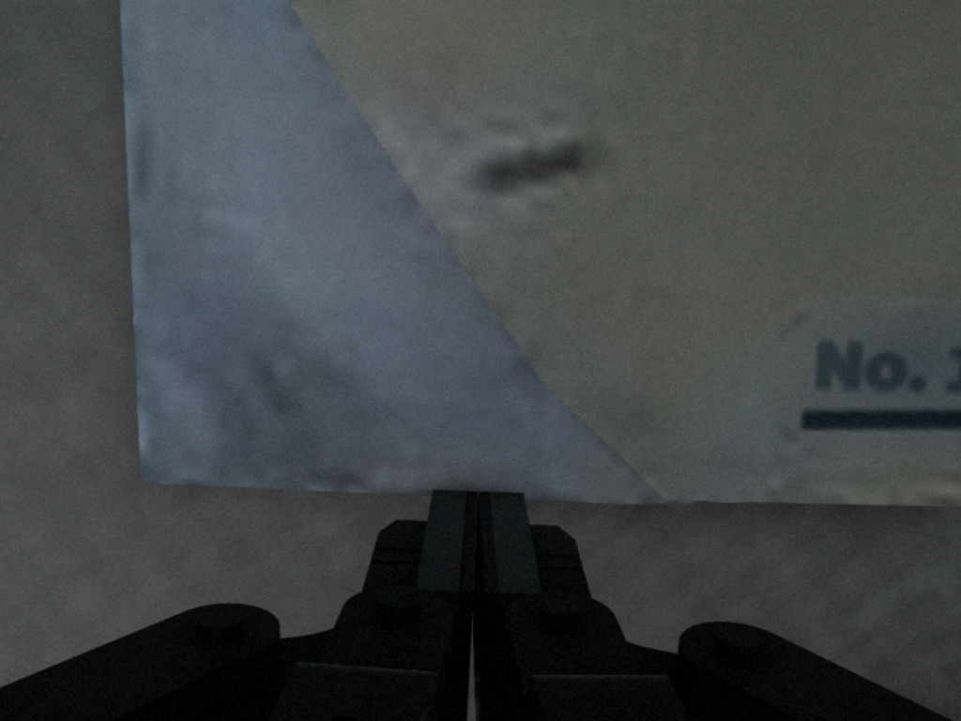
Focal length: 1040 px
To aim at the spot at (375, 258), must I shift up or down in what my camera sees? The answer is up.
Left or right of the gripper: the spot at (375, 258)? Should be left.
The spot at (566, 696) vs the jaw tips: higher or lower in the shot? The spot at (566, 696) is lower in the shot.
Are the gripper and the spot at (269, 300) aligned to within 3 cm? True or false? false
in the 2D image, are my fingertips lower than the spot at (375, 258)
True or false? True.
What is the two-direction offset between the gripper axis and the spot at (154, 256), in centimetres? The offset is 4.5 cm to the left and 4.5 cm up.
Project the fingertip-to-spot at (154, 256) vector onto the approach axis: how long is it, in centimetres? 0.6 cm ahead.
